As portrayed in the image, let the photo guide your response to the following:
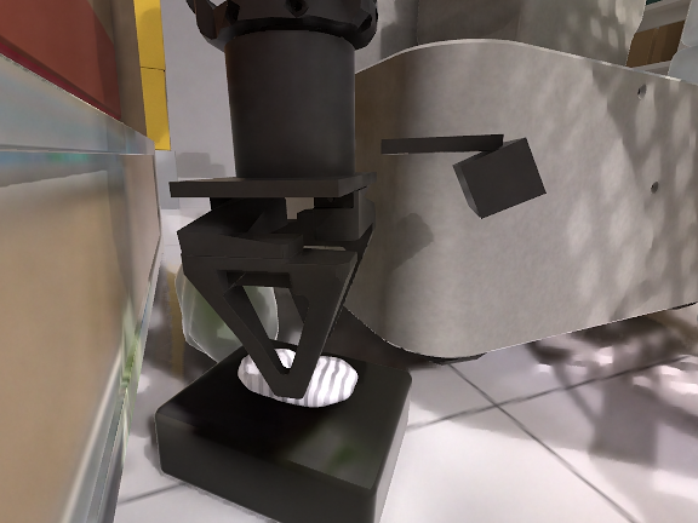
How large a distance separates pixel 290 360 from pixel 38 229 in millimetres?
136

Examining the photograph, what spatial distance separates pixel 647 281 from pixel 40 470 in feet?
1.350

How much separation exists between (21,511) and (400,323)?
199 mm

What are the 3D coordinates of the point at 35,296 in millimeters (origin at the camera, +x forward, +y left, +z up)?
(107, 97, -11)

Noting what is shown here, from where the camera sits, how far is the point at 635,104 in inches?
9.85

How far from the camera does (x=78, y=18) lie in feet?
0.533

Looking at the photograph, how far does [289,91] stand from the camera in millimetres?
137

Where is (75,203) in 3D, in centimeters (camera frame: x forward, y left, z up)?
(15.5, 12.2, 2.6)

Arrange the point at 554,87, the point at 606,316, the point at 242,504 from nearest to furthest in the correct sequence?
the point at 242,504
the point at 554,87
the point at 606,316

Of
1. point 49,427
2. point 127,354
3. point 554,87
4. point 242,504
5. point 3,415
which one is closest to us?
point 3,415

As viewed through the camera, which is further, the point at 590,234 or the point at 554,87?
the point at 590,234

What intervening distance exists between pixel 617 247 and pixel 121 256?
374 mm

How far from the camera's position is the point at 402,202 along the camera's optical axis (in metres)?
0.228

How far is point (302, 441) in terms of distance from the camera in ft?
0.566

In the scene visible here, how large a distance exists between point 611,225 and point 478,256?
0.128m

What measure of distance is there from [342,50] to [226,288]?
107 mm

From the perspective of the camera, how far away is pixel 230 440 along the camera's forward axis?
0.173 metres

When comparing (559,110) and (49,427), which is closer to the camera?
(49,427)

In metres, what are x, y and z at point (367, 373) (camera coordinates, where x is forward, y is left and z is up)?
(0.232, -0.011, -0.073)

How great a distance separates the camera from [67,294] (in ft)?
0.441

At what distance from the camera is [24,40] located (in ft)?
0.327

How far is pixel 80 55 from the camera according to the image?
0.162 m

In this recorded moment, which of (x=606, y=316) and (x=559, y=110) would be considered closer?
(x=559, y=110)
